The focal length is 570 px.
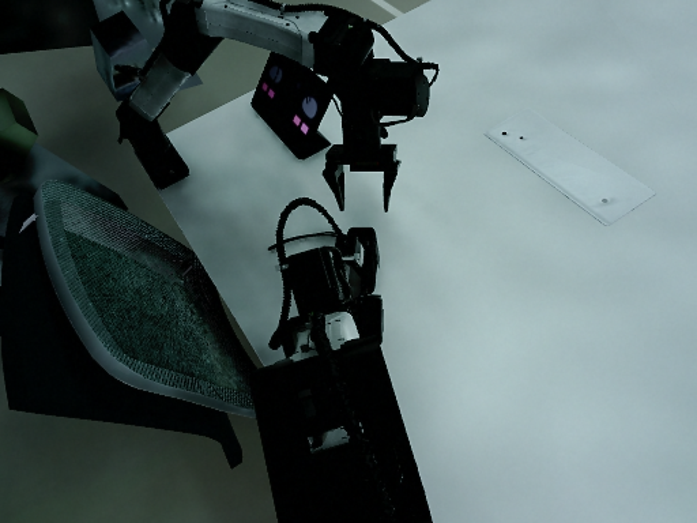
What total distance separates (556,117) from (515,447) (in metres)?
0.641

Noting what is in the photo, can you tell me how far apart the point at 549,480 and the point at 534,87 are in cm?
76.3

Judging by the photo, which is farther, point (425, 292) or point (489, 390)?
point (425, 292)

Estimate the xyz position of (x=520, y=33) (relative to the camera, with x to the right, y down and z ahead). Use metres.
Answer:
(0.378, -0.500, 1.245)

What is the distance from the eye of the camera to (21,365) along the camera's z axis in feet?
2.158

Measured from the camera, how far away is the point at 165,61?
2.942 feet

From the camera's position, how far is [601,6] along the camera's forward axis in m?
1.260

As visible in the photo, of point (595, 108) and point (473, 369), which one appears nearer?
point (473, 369)

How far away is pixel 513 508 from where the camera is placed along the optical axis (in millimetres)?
685

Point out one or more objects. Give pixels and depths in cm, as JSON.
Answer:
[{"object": "chair", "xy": [94, 330], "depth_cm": 66.4}]

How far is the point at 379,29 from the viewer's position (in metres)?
0.788

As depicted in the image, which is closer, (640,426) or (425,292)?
(640,426)

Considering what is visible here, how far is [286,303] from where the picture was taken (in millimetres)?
648

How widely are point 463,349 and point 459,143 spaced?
432 millimetres

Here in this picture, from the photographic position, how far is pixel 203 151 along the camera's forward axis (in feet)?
3.835

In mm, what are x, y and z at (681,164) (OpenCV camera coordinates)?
(563, -165, 961)

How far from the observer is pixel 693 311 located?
800mm

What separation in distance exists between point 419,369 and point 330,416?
42.7 centimetres
